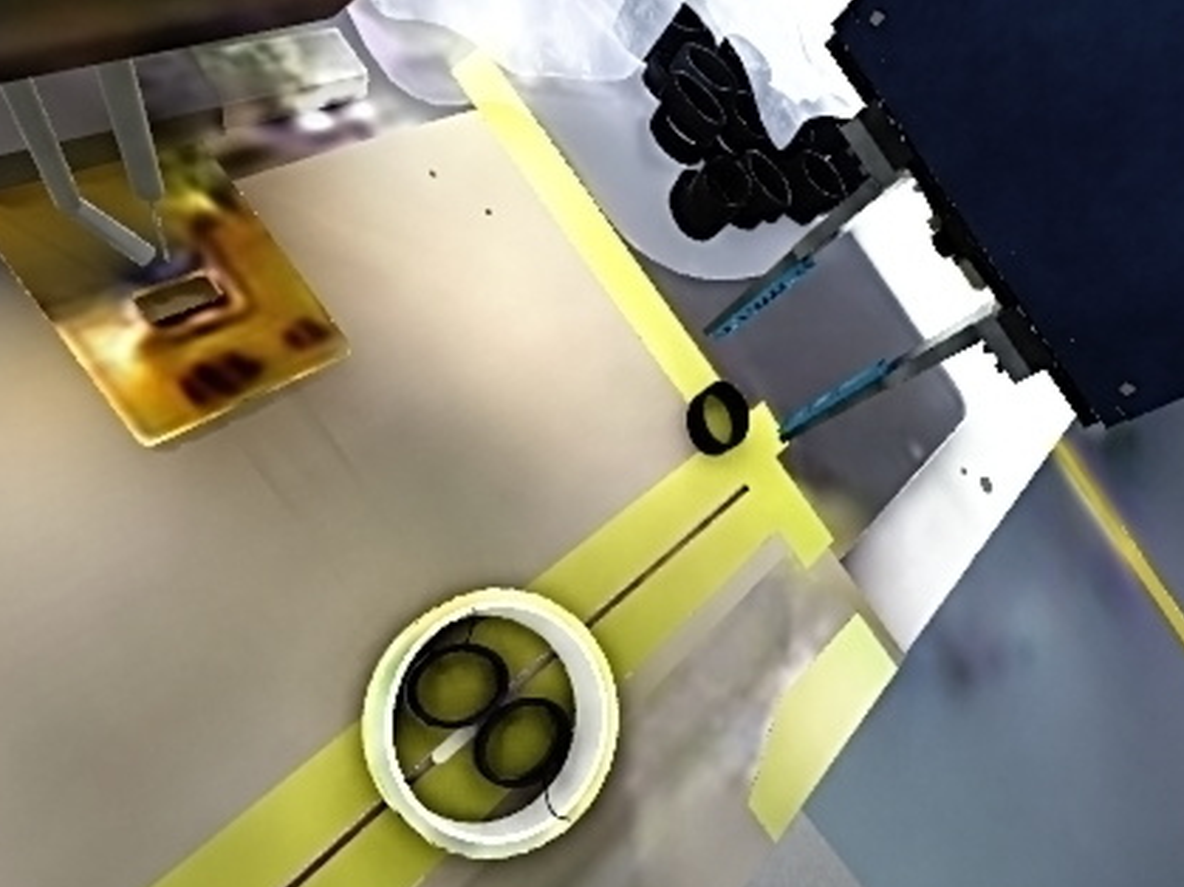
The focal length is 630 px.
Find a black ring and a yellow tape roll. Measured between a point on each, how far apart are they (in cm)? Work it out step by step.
Black ring: pixel (498, 716), depth ≈ 22.3 cm
Yellow tape roll: pixel (597, 727), depth ≈ 22.9 cm
Gap across the image ≈ 3.6 cm
Depth gap = 22.9 − 22.3 = 0.6 cm
Straight-line distance = √(gap across the image² + depth gap²) = √(3.6² + 0.6²) = 3.6 cm
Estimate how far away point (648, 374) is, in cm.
30.8
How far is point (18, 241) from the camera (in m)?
0.206
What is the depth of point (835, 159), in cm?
39.3
